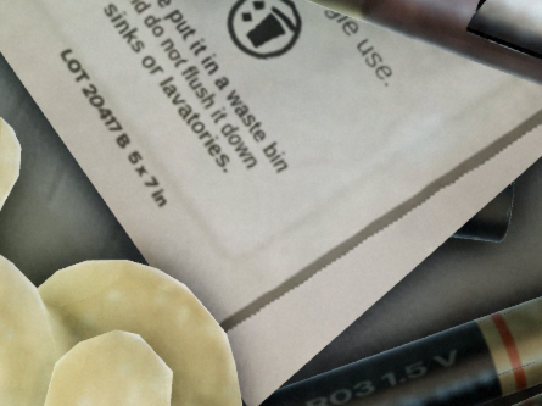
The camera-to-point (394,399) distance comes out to 12.5 in.
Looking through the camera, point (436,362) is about 12.5 in away.
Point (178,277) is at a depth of 12.4 in.
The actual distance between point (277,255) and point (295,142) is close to 0.6 in.
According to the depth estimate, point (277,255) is 12.4 in from the camera.
